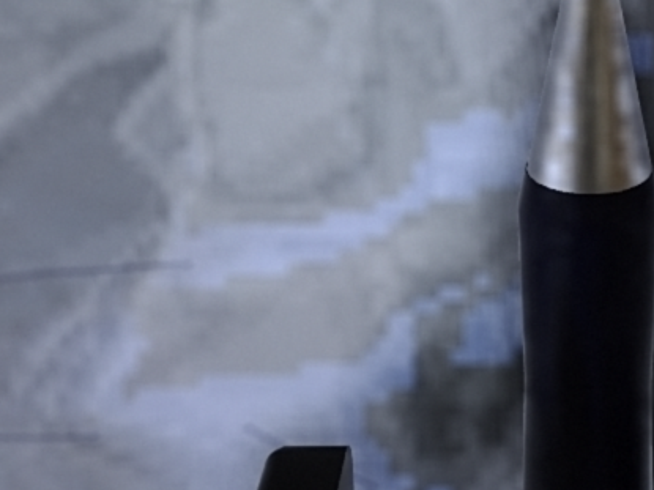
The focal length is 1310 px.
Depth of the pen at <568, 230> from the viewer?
Looks like 96 mm.

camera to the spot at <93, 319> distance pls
114 mm from the camera.

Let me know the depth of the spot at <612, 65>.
The spot at <612, 65> sits about 92 mm away.

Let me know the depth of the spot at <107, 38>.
102 mm.

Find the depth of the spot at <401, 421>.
About 122 mm.

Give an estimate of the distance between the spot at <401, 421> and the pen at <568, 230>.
About 33 mm, straight-line.

